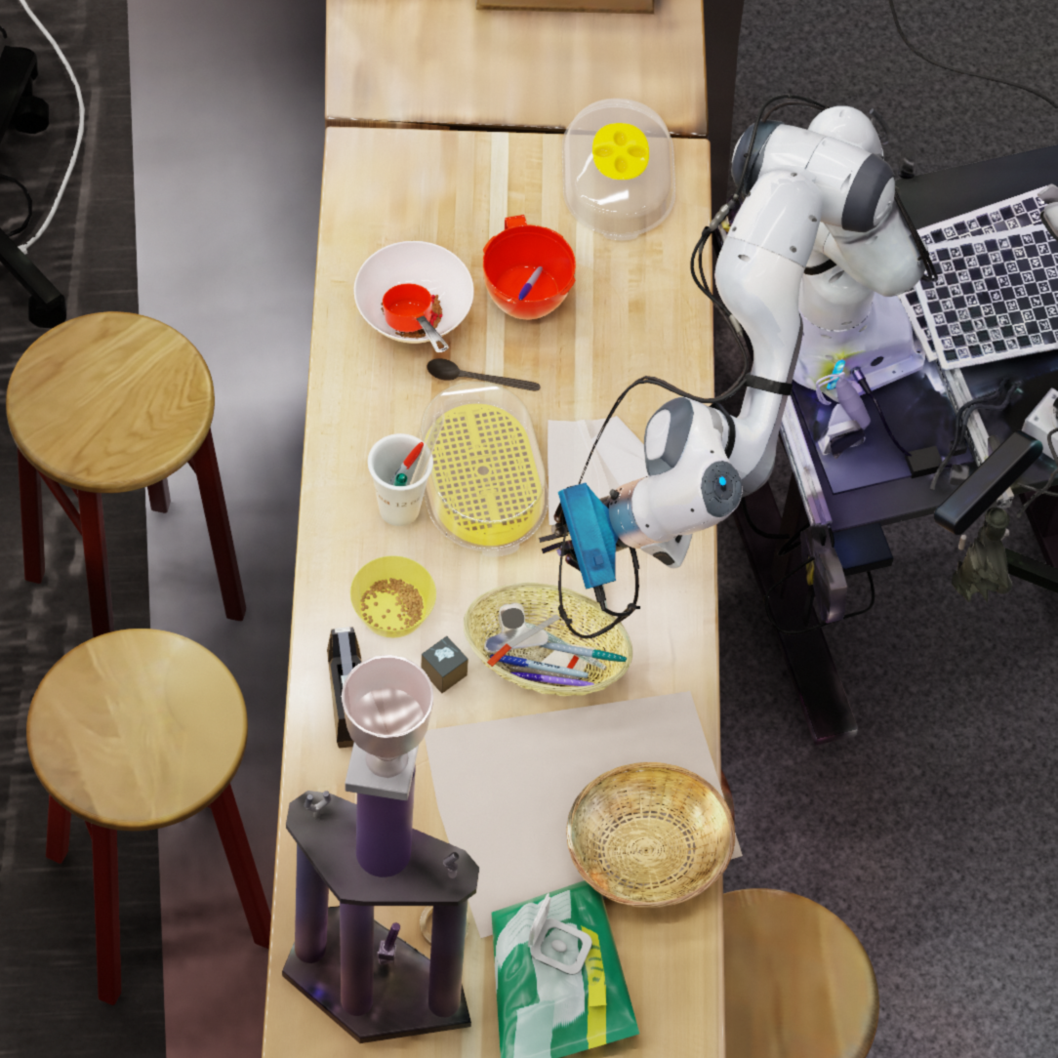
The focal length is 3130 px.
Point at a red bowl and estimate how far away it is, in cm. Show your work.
Location: (517, 236)
Edge pixels: (487, 242), (566, 295)
Size in pixels = sqrt((566 - 487)^2 + (295 - 242)^2) = 95 px
True size ≈ 14.4 cm
Depth = focal length * true size / size in pixels = 3130 * 14.4 / 95 = 474.4 cm
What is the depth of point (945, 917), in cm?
520.0
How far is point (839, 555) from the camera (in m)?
4.599
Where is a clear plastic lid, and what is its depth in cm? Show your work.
Location: (623, 183)
Edge pixels: (562, 169), (674, 169)
Size in pixels = 674 - 562 = 112 px
True size ≈ 17.1 cm
Depth = focal length * true size / size in pixels = 3130 * 17.1 / 112 = 477.9 cm
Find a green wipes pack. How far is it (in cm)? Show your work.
Location: (548, 967)
Edge pixels: (529, 899), (570, 1054)
Size in pixels = sqrt((570 - 529)^2 + (1054 - 899)^2) = 160 px
True size ≈ 21.7 cm
Depth = focal length * true size / size in pixels = 3130 * 21.7 / 160 = 424.5 cm
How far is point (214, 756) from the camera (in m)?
4.629
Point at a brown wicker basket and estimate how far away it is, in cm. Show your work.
Location: (591, 791)
Edge pixels: (566, 834), (734, 834)
Size in pixels = 734 - 566 = 168 px
True size ≈ 22.6 cm
Depth = focal length * true size / size in pixels = 3130 * 22.6 / 168 = 421.1 cm
